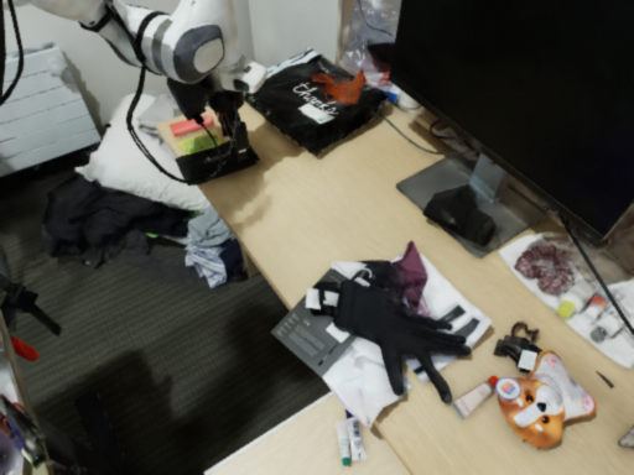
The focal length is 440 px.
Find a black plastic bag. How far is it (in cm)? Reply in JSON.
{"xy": [290, 105], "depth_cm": 114.1}
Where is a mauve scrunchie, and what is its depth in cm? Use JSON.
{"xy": [521, 266], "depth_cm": 82.2}
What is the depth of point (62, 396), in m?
1.438
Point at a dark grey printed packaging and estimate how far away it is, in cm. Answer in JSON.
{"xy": [311, 350], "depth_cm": 72.8}
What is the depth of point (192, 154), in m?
1.032
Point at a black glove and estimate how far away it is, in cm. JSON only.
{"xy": [358, 318], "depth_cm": 72.2}
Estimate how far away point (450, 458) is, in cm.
62.9
